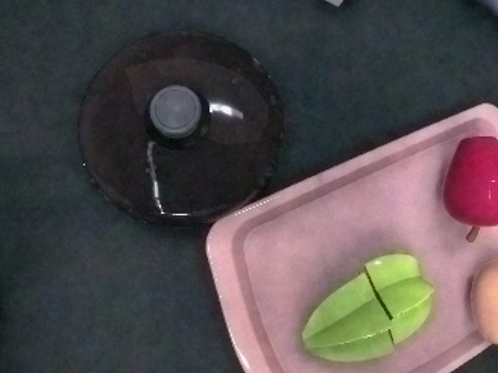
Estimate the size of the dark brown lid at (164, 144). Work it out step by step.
Actual size ≈ 11.2 cm
Edge pixels: (108, 201), (253, 56)
Size in the image = sqrt((253 - 108)^2 + (201 - 56)^2) = 205 px
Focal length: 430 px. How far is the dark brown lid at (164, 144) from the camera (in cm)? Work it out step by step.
Depth = focal length * actual size / size in the image = 430 * 11.2 / 205 = 23.5 cm
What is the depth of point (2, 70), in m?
0.24
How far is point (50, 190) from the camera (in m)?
0.24
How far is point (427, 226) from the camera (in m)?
0.24
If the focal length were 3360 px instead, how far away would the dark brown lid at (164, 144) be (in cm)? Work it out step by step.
Depth = focal length * actual size / size in the image = 3360 * 11.2 / 205 = 183.6 cm
